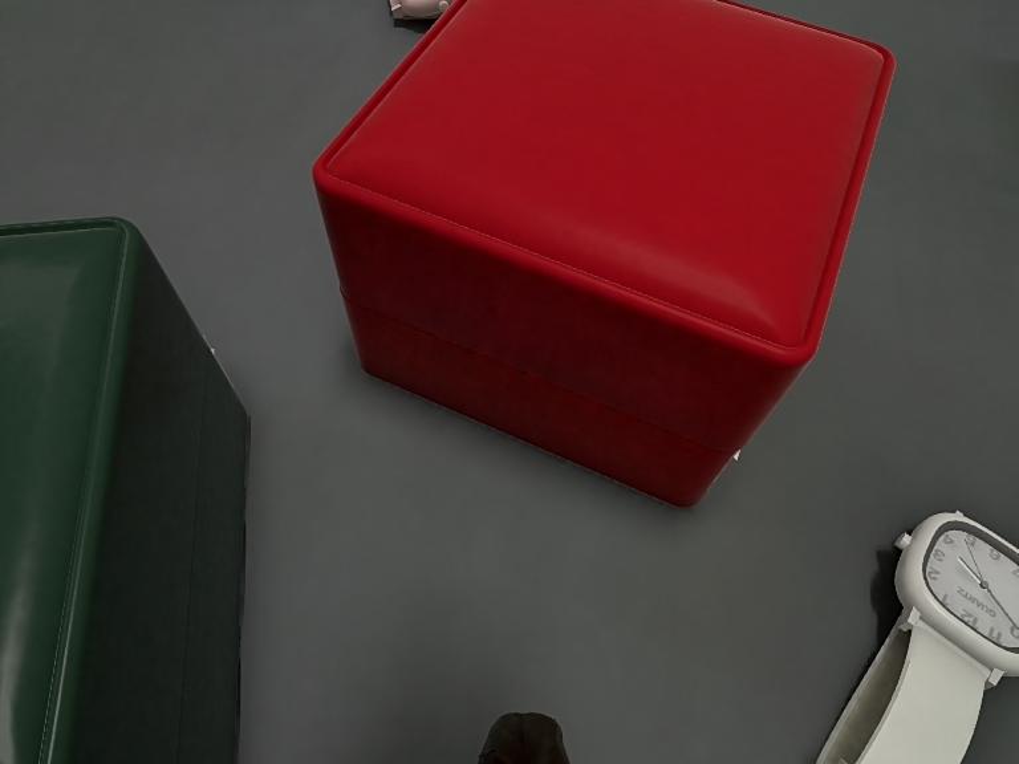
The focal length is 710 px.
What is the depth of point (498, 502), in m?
0.186
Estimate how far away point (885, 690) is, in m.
0.161
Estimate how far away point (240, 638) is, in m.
0.166
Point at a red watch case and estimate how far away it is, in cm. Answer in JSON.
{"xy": [660, 196], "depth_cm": 13.5}
